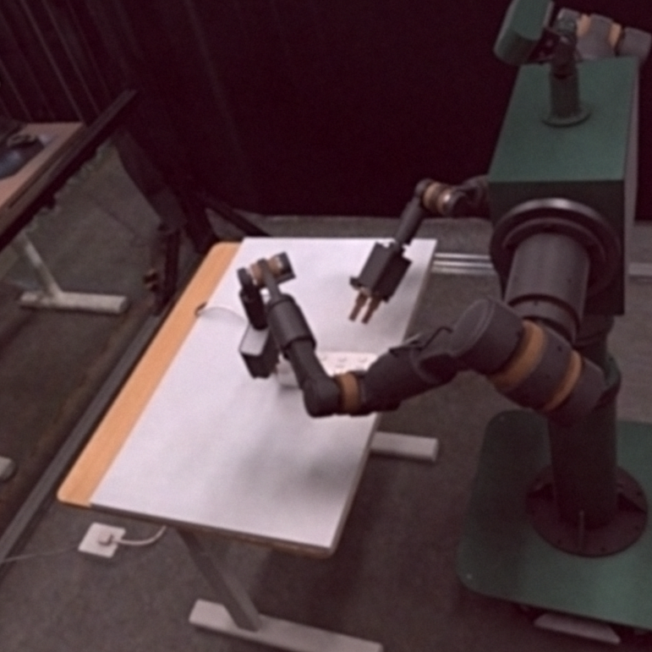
Prompt: Estimate the distance from the camera to the surface at (175,202). Reply in plain English.
Response: Seen from the camera, the surface at (175,202) lies at a depth of 2.90 metres.

Prompt: What's the straight distance from the surface at (221,366) over to the surface at (176,368)? Reply in plain English.
Response: The surface at (176,368) lies at a distance from the surface at (221,366) of about 0.11 metres.

Prompt: Depth reading at the surface at (221,366)? Reply in plain English.
Response: Relative to the camera, the surface at (221,366) sits at a depth of 1.70 metres.

Prompt: From where the camera sits, does the surface at (427,173) lie nearer than the surface at (176,368)?
Response: No

Prompt: For the log: distance between the surface at (573,572) and the surface at (102,380)? Reply in plain English.
Response: In the real scene, the surface at (573,572) and the surface at (102,380) are separated by 1.79 metres, point to point.

Prompt: Please report the distance between the lens and the surface at (131,22). Reply in plain English.
Response: The surface at (131,22) appears at a camera distance of 2.86 metres.

Prompt: The surface at (175,202) is how far from the surface at (427,173)? Reply in plain English.
Response: Taking depth into account, the surface at (427,173) and the surface at (175,202) are 0.93 metres apart.

Prompt: Which is further off, the surface at (102,380) or the surface at (573,572)? Reply in plain English.
Response: In this photo, of the surface at (102,380) and the surface at (573,572), the more distant one is the surface at (102,380).

